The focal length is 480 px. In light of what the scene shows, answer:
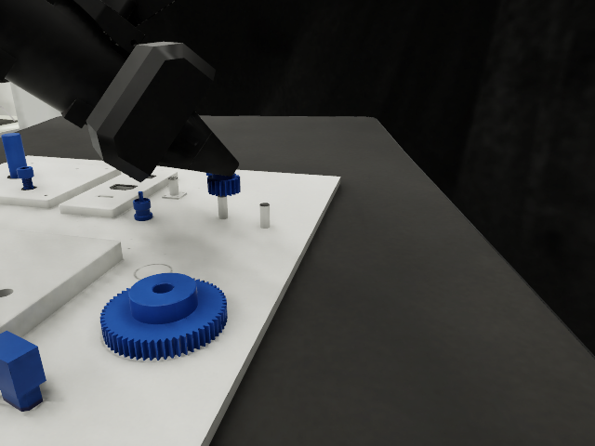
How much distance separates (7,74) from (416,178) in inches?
15.79

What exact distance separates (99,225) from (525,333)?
0.31 metres

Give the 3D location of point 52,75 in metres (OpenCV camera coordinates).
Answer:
(-0.123, -0.074, 0.242)

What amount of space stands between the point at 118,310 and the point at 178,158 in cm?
9.6

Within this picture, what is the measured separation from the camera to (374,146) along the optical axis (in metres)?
0.68

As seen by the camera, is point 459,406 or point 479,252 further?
point 479,252

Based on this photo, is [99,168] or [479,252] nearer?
[479,252]

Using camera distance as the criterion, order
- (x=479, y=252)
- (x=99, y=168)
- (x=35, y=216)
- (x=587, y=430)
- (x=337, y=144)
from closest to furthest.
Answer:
1. (x=587, y=430)
2. (x=479, y=252)
3. (x=35, y=216)
4. (x=99, y=168)
5. (x=337, y=144)

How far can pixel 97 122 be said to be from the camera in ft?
0.69

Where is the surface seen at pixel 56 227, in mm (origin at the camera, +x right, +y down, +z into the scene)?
(-187, 3, 372)

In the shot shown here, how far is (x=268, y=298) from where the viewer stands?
27.4 cm

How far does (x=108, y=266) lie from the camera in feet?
0.99

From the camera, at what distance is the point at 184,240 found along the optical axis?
35.0cm

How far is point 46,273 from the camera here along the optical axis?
0.27 metres

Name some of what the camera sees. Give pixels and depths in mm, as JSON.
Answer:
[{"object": "blue peg", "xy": [14, 155], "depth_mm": 457}, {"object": "small blue cylinder", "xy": [141, 214], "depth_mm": 384}, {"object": "small blue gear", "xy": [213, 180], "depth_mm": 324}, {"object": "large blue toothed wheel", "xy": [165, 318], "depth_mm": 231}, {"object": "blue bolt", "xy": [25, 172], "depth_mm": 424}]

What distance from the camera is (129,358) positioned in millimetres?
223

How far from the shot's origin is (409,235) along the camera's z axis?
38.2 cm

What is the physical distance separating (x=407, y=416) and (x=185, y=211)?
26.5cm
